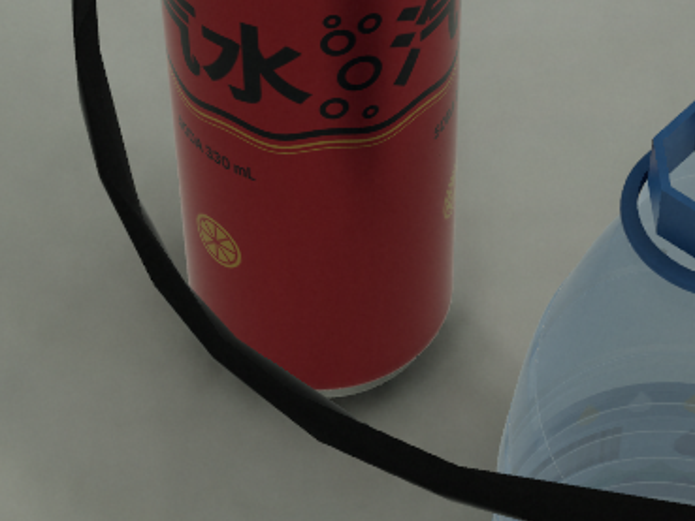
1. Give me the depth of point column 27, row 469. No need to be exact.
~20 inches
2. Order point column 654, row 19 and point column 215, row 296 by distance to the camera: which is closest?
Point column 215, row 296
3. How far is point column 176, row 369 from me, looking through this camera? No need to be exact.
~21 inches
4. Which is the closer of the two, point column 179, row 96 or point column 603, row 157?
Point column 179, row 96
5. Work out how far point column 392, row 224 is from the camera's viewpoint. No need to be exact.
~19 inches
